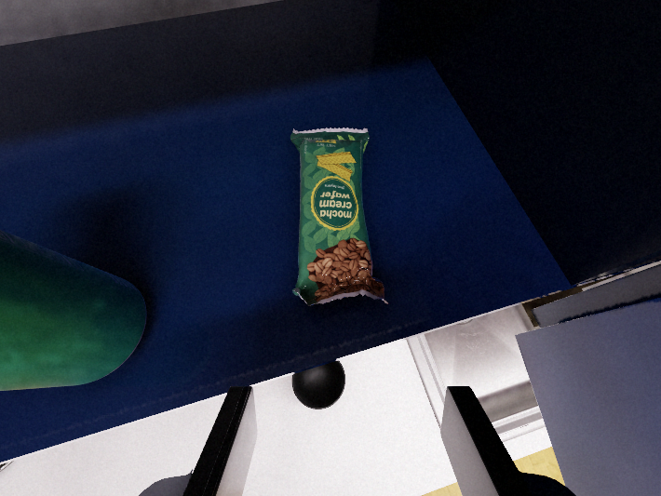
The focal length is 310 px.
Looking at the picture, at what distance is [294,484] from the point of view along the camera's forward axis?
67.3 cm

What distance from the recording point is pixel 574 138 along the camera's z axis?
0.507 feet

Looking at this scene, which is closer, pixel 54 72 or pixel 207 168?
pixel 207 168

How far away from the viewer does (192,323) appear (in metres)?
0.174

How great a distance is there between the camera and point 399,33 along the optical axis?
276 millimetres

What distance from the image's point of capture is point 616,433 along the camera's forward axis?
161 millimetres

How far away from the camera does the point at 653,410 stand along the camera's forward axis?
0.463ft

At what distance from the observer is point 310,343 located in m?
0.169

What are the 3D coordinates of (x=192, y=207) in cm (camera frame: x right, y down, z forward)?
(-9.1, -2.7, 20.4)

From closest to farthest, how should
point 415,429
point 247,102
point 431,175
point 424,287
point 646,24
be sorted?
point 646,24, point 424,287, point 431,175, point 247,102, point 415,429

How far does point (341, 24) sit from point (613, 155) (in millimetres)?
248

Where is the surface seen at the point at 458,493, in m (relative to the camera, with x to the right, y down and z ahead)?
(0.570, 1.087, 1.363)

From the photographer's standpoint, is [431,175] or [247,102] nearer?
[431,175]

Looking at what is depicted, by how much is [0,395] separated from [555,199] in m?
0.317

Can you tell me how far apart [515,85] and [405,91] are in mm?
87

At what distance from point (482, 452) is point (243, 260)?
0.152 m

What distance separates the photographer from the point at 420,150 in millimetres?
222

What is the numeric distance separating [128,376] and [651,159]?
26.4 cm

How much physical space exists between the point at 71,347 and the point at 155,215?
100 mm

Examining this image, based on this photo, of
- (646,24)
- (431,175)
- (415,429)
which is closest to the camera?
(646,24)

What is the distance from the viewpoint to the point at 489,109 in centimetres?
20.8

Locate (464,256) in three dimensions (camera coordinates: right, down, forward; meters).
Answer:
(0.083, 0.005, 0.189)

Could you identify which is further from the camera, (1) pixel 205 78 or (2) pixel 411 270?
(1) pixel 205 78
